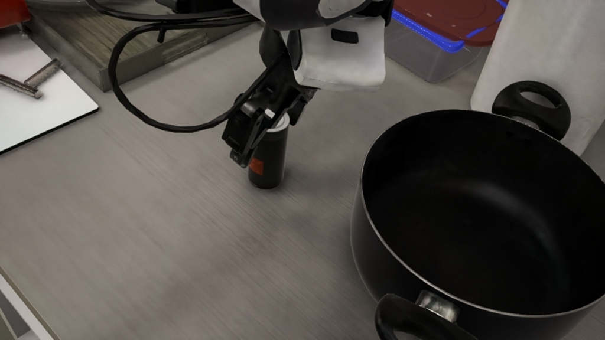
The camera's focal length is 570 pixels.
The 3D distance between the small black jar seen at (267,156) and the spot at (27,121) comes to 297 mm.
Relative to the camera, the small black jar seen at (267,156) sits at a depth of 600 mm.
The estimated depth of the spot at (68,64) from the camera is 759 mm.
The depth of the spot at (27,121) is 670 mm.
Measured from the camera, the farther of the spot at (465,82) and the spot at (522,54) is the spot at (465,82).
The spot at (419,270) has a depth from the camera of 585 mm.
